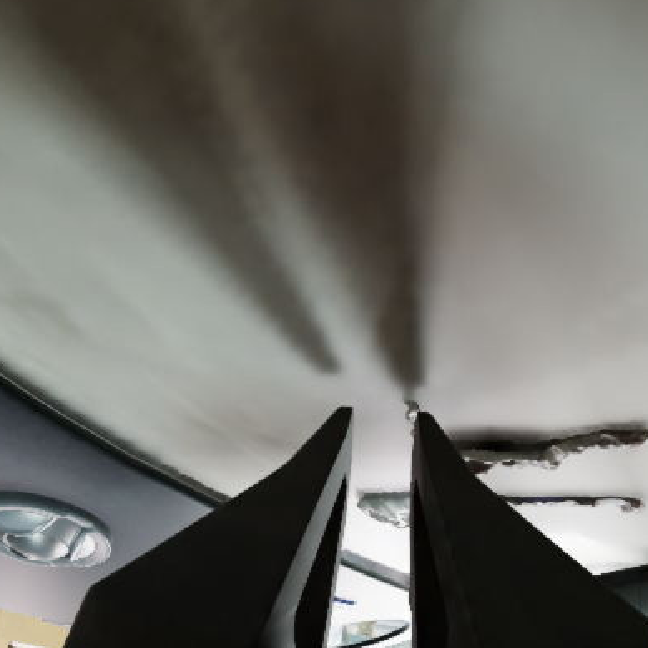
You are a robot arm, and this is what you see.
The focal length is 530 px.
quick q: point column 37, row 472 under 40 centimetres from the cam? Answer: Yes.
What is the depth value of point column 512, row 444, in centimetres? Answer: Its depth is about 12.3 centimetres.
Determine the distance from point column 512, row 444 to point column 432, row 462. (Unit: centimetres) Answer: About 4.9 centimetres.
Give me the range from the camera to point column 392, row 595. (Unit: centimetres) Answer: About 42.7 centimetres.
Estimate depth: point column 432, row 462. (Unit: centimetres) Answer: I'd estimate 8.3 centimetres.
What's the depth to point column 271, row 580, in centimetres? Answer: 5.1 centimetres.
